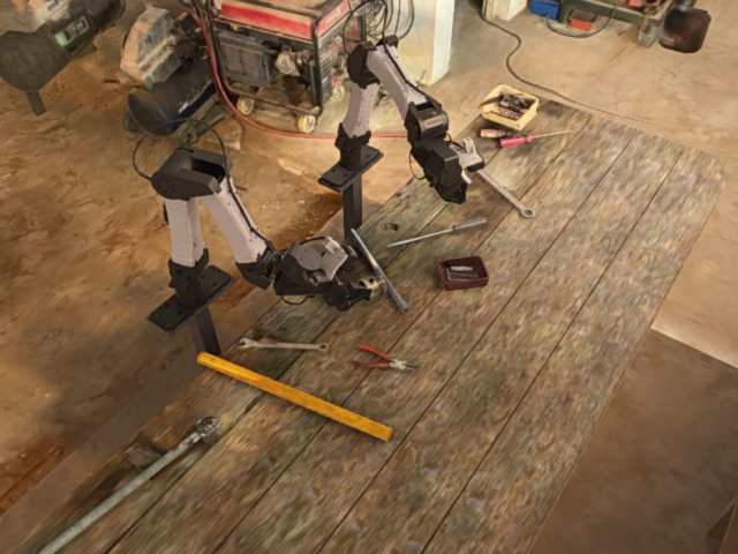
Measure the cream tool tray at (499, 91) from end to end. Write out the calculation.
Actual size ≈ 15.6 cm
Edges: (486, 97), (533, 117)
Size in the image = √((533 - 486)² + (117 - 97)²) = 51 px
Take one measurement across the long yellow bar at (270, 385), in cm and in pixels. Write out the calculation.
Actual size ≈ 44.1 cm
Edges: (198, 356), (390, 435)
Size in the image = √((390 - 198)² + (435 - 356)²) = 208 px
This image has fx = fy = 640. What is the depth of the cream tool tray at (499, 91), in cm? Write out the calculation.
Distance from the camera = focal length × actual size / size in the image = 640 × 15.6 / 51 = 195.8 cm
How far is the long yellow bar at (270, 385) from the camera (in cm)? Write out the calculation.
Distance from the camera = focal length × actual size / size in the image = 640 × 44.1 / 208 = 135.7 cm
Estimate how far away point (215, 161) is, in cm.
120.2
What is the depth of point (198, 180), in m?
1.161
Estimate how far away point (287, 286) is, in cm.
132.5
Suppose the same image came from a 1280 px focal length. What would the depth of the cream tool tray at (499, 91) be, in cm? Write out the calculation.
Distance from the camera = focal length × actual size / size in the image = 1280 × 15.6 / 51 = 391.5 cm
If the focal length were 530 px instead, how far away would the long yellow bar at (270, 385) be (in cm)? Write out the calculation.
Distance from the camera = focal length × actual size / size in the image = 530 × 44.1 / 208 = 112.4 cm
